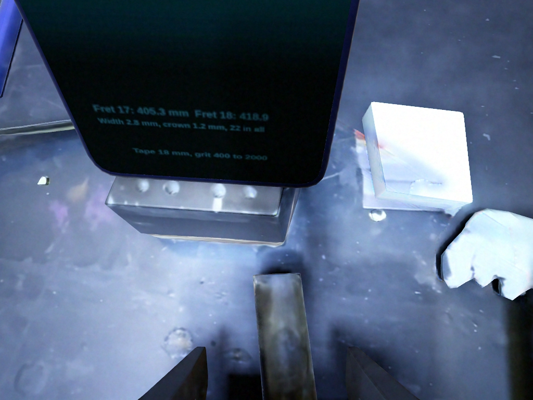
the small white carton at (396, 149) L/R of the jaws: right
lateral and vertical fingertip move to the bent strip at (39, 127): left: 11 centimetres and up: 7 centimetres
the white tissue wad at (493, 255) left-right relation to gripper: right
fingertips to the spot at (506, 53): 20 centimetres
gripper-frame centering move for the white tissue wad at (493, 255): right: 9 centimetres and up: 2 centimetres
